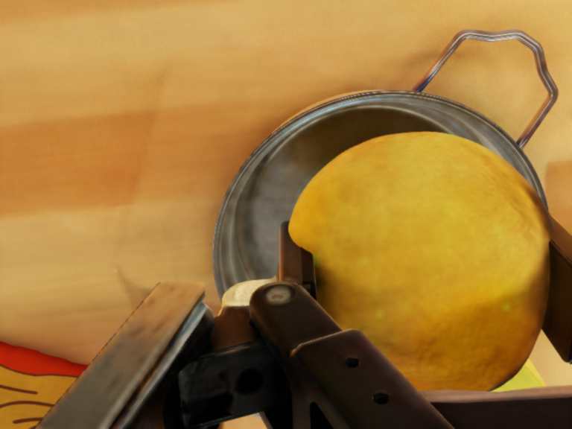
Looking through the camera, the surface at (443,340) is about 133 mm away.
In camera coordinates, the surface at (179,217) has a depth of 217 mm.
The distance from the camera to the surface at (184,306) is 112 mm.
